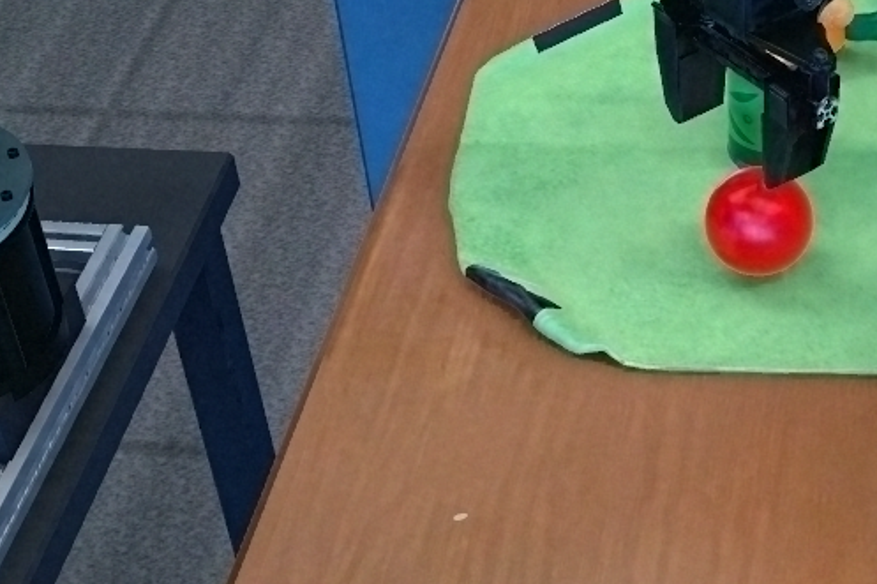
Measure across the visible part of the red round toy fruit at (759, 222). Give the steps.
Actual span ≈ 4.5 cm
Endpoints: (707, 201), (808, 243)
Apparent span = √((808 - 707)² + (243 - 201)²) = 109 px
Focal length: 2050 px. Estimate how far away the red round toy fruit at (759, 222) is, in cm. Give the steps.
Distance from the camera = focal length × actual span / apparent span = 2050 × 4.5 / 109 = 84.6 cm
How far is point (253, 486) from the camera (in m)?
1.120
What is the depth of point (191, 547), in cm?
173.3
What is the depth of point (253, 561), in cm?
76.1
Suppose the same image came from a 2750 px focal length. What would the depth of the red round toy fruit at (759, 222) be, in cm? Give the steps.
Distance from the camera = focal length × actual span / apparent span = 2750 × 4.5 / 109 = 113.5 cm
